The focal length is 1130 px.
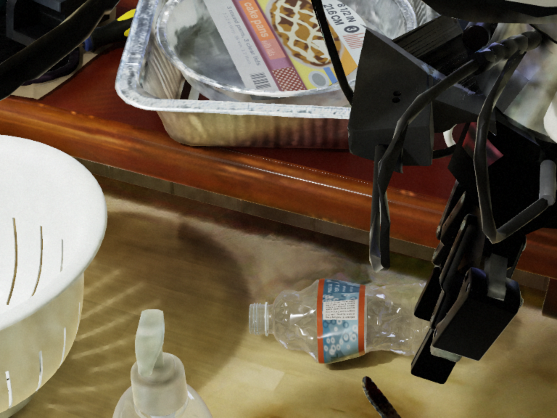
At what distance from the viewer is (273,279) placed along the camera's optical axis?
1.041 metres

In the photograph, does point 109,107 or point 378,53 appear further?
point 109,107

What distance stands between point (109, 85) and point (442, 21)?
468 millimetres

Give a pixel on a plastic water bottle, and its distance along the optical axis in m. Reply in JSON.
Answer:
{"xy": [329, 319], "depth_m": 0.927}

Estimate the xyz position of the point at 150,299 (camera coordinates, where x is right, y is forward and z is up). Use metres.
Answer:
(-0.116, 1.024, -0.082)

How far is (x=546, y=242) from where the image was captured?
0.833 meters

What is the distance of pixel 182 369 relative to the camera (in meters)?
0.626

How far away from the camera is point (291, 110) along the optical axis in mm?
869

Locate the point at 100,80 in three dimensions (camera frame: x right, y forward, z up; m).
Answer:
(-0.161, 1.025, 0.117)

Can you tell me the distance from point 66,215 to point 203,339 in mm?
162

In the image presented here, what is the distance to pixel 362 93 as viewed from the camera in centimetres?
53.9

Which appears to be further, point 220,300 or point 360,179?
point 220,300

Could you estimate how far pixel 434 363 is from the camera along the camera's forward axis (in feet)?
2.129

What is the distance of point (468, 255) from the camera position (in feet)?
2.003

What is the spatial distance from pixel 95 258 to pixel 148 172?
0.480ft

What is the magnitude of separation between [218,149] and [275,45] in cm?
11.1

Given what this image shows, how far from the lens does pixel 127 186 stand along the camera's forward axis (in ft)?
3.820

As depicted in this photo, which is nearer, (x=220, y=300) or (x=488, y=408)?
(x=488, y=408)
